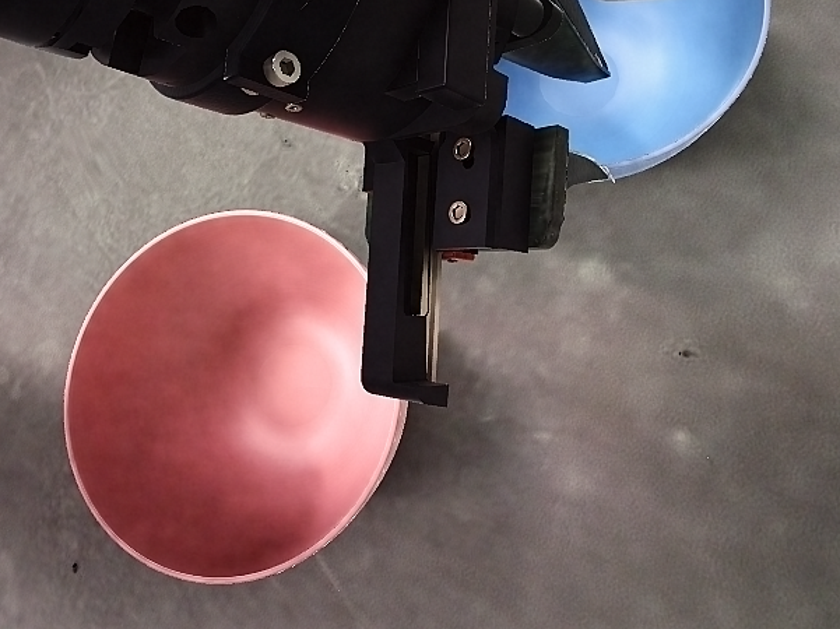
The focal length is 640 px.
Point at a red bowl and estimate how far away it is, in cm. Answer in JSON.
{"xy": [213, 477], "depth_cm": 30.4}
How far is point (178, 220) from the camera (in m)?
0.362
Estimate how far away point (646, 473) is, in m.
0.290
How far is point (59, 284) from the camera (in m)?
0.367
